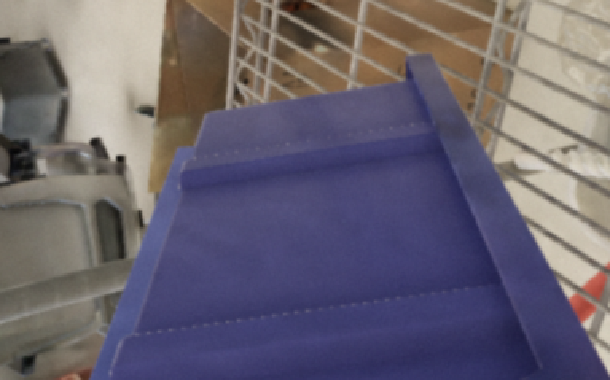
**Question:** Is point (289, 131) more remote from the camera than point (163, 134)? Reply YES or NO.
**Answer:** NO

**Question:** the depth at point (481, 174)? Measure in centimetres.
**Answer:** 28.8

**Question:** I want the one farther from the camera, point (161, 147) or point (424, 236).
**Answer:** point (161, 147)

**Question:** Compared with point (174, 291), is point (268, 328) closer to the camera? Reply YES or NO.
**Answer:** YES

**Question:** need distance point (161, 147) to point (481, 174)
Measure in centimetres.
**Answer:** 117.6

